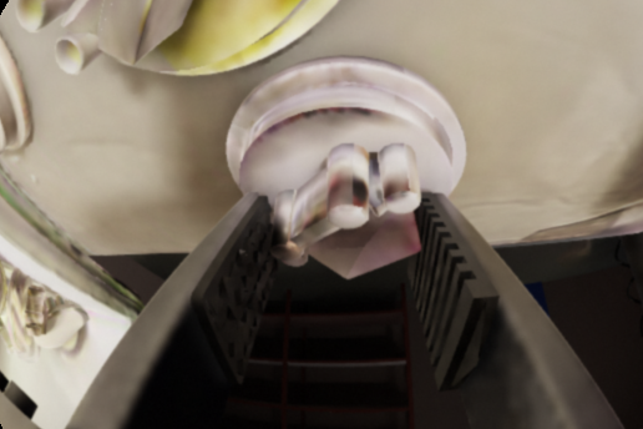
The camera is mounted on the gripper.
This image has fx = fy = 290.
distance from fingertips to the white disc at x=59, y=318? Report lengths in cm. A rough figure will do. Tell me briefly. About 27 centimetres straight-line.
